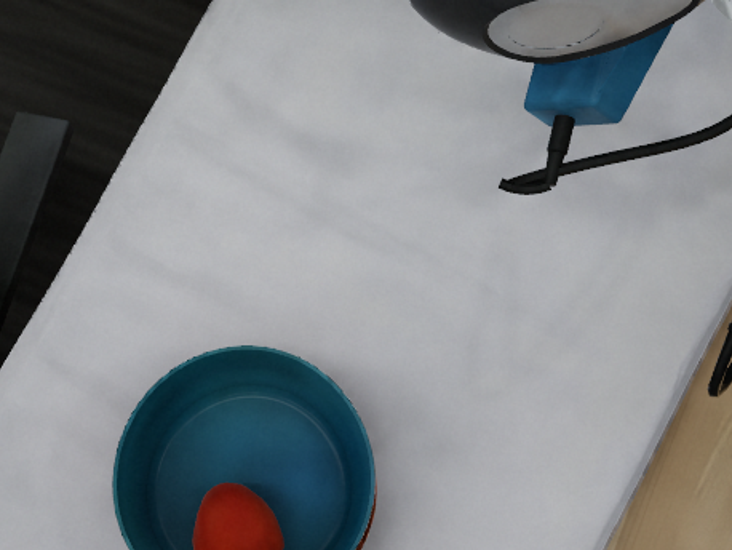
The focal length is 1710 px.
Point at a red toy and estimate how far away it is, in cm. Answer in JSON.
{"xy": [234, 522], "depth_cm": 77.1}
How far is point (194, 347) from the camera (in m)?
0.853
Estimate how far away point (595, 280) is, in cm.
84.8
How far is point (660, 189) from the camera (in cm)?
85.3
